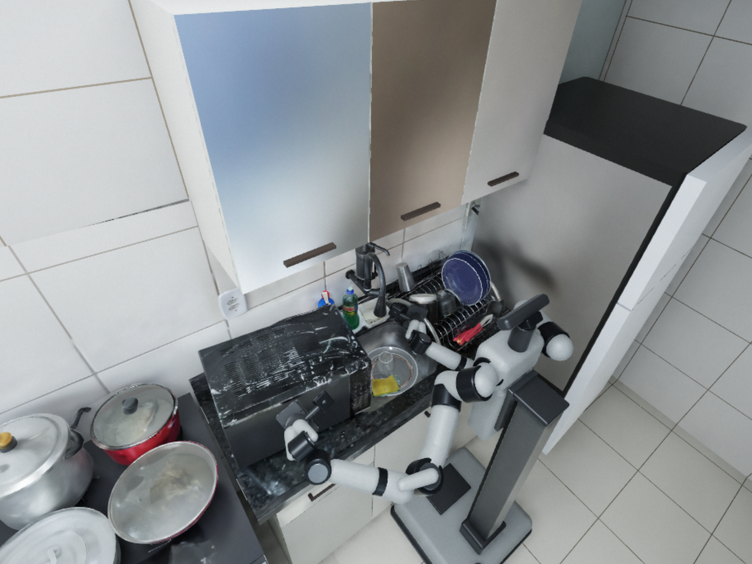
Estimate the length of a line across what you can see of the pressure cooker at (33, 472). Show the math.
Real span ≈ 26.2 cm
Edge pixels: (11, 421), (50, 512)
Span in the image = √((50 - 11)² + (512 - 421)²) = 99 px
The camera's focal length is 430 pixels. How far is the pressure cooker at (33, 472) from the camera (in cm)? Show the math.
Distance from the camera = focal length × real span / span in the image = 430 × 26.2 / 99 = 113.8 cm
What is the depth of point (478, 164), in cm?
143.7
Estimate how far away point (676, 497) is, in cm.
228.2
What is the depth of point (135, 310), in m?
1.26
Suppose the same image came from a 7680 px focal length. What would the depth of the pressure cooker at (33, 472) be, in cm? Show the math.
Distance from the camera = focal length × real span / span in the image = 7680 × 26.2 / 99 = 2032.5 cm
